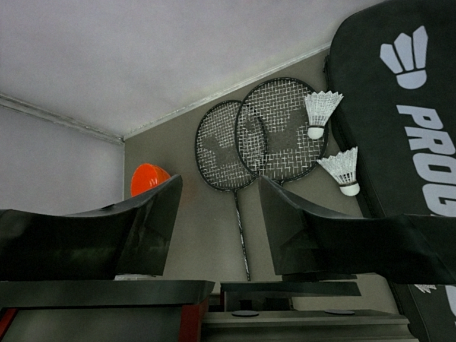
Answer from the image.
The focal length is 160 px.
Should the hand be moved left or right to match up with the point at (395, 158)?
Right.
Test item: indicate whether the white shuttlecock near (350, 187) is located left or right of the gripper.
Right.
Which one's closer to the fingers, the point at (278, 65) or the point at (362, 130)?
The point at (362, 130).
How far does the arm still need to advance before the fingertips are even with the point at (395, 158)?
8.0 centimetres.
Quick check: fingertips to the white shuttlecock near (350, 187), along the approach axis, how far?
5.2 centimetres.
